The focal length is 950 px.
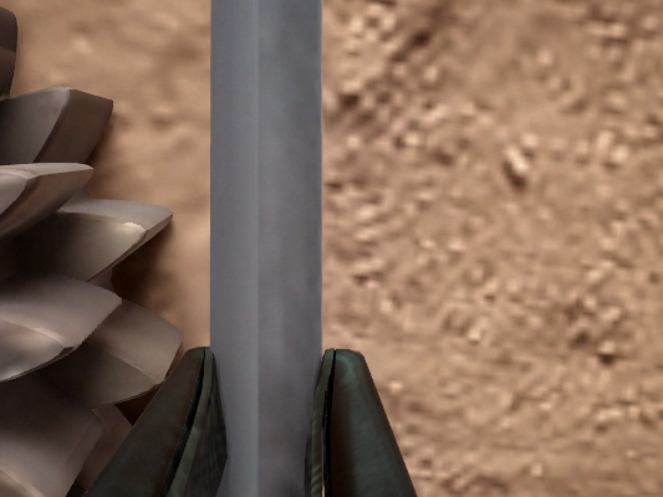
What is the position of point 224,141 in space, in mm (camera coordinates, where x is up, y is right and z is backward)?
(11, -11, -102)

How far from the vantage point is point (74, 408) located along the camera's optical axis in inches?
8.23

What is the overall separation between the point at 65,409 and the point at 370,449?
13.5 cm

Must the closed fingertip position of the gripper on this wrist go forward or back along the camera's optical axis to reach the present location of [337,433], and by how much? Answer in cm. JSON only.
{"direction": "back", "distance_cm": 1.9}

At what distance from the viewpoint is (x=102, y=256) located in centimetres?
21.3

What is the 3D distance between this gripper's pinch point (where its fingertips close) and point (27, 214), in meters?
0.090

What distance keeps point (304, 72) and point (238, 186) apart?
1.4 centimetres

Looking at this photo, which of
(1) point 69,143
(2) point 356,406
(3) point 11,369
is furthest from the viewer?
(1) point 69,143

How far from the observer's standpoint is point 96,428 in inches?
8.26

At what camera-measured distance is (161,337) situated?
25.1 centimetres

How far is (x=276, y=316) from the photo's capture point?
3.88 inches

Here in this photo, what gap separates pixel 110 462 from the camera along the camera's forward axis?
0.083 metres

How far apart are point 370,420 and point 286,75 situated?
0.037 meters

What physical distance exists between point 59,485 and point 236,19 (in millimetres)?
107

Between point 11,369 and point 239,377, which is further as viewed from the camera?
point 11,369

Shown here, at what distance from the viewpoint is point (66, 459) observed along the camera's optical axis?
18.5 centimetres

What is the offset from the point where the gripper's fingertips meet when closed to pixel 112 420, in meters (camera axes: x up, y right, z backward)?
(-0.031, -0.053, -0.157)

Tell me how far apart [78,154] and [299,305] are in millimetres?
166

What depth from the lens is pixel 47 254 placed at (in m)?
0.213

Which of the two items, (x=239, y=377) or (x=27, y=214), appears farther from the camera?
(x=27, y=214)

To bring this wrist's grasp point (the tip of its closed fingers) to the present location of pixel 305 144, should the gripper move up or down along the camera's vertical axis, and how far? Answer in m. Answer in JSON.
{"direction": "up", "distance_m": 0.028}

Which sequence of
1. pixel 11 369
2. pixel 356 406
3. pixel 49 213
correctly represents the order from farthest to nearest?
pixel 49 213
pixel 11 369
pixel 356 406

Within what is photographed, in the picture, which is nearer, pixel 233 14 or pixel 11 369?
pixel 233 14

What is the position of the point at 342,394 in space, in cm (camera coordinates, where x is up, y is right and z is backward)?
(-1.5, 0.1, -9.5)

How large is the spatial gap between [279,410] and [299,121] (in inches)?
1.20

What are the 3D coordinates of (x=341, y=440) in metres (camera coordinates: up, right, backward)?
(-0.018, 0.001, -0.087)

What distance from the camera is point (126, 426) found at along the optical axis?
27.0 centimetres
